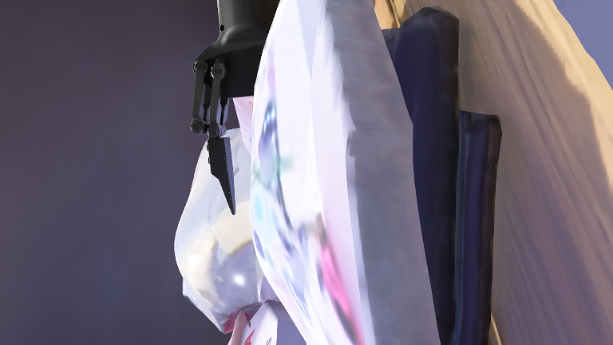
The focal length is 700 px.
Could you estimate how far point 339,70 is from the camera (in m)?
0.294

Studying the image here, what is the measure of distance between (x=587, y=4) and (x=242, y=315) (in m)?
0.716

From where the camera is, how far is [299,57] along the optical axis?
1.284 feet

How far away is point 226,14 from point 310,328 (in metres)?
0.232

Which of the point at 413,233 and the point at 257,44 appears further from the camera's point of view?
the point at 257,44

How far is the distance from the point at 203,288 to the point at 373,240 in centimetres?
67.2

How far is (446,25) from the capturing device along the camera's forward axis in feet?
1.136

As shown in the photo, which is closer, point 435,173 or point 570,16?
point 570,16

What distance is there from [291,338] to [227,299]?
0.134 metres

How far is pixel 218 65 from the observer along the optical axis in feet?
1.690

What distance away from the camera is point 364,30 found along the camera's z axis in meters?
0.324

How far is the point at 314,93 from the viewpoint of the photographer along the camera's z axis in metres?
0.363

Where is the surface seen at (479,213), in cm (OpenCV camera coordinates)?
(7.8, 1.9, 31.8)

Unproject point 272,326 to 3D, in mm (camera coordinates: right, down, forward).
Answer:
(-38, 174, 796)

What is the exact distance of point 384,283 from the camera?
9.22 inches

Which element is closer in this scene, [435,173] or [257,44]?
[435,173]

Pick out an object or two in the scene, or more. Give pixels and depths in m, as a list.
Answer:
- folded white printed cloth (309,140): 0.378 m

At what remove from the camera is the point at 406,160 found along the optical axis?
0.821 ft
